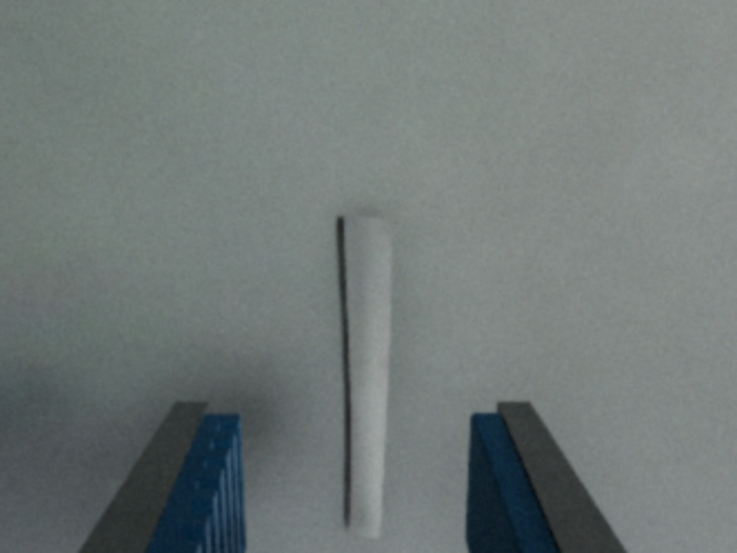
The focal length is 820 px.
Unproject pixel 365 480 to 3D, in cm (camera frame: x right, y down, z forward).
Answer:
(0.0, 3.0, 12.0)

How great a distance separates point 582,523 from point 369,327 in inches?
2.10

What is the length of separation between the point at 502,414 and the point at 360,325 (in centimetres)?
3.3

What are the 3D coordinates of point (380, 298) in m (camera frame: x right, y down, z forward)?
(0.002, 0.003, 0.113)

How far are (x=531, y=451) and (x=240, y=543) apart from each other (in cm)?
3.3

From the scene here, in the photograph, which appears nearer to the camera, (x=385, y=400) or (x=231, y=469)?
(x=231, y=469)

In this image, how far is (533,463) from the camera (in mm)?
75

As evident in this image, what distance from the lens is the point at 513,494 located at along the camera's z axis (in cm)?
7.1

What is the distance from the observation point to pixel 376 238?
111 mm

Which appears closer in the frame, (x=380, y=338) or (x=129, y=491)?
(x=129, y=491)

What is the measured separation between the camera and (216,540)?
70mm

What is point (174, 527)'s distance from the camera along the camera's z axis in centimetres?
6.5

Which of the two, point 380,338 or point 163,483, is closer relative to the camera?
point 163,483

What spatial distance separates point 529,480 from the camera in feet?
0.238

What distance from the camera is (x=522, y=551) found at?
62 millimetres

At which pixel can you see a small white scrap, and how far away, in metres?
(362, 243), 0.112 metres

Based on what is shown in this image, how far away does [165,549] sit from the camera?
0.202ft

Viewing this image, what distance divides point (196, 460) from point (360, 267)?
0.143 ft
